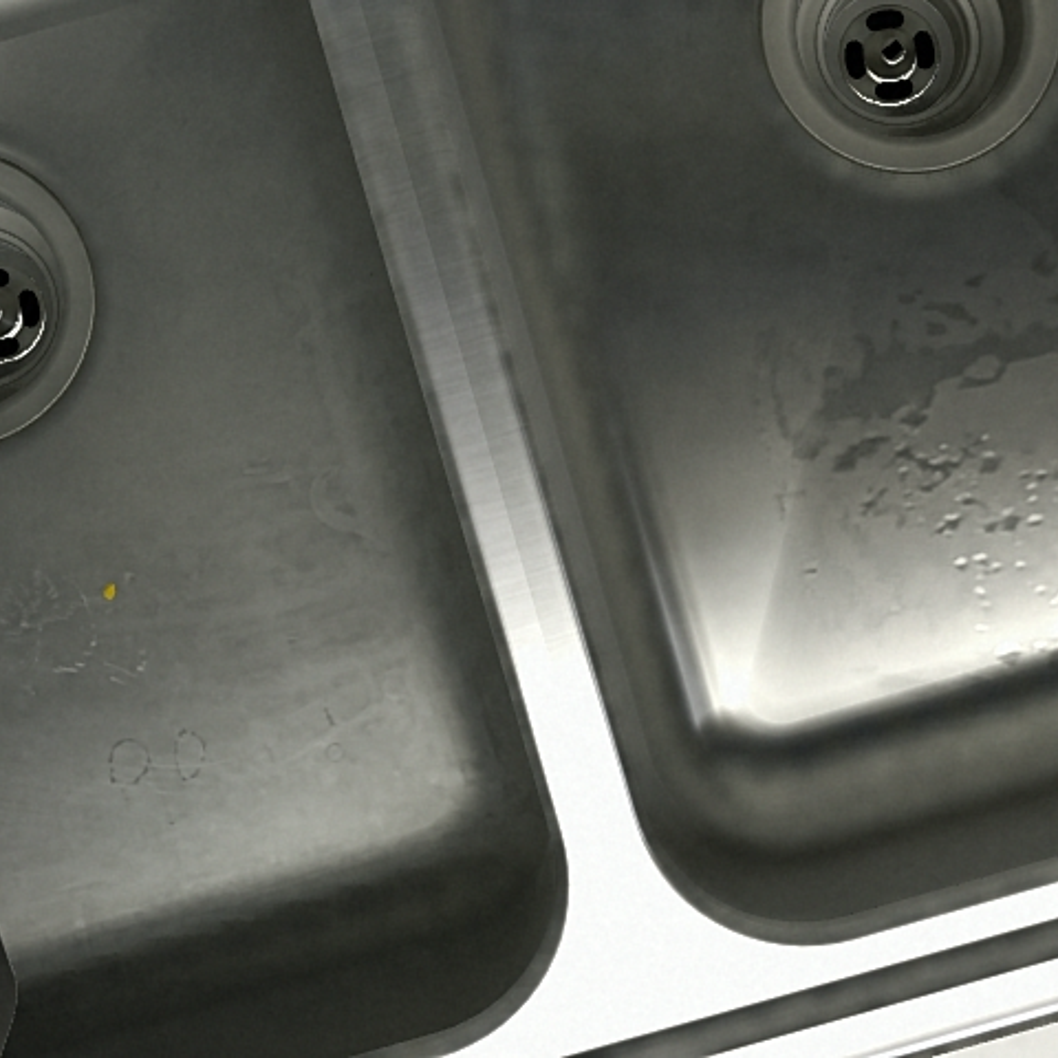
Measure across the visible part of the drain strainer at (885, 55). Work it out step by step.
Physical size: about 4.2 cm
Endpoints: (838, 55), (940, 55)
Size in pixels = 940 - 838 = 102 px
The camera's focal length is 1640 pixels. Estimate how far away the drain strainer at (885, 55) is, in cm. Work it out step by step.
Depth = focal length * physical size / size in pixels = 1640 * 4.2 / 102 = 67.5 cm
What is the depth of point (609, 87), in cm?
61.1
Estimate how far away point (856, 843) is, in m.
0.572
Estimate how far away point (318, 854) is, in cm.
61.8
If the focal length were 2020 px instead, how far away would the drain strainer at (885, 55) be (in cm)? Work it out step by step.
Depth = focal length * physical size / size in pixels = 2020 * 4.2 / 102 = 83.2 cm
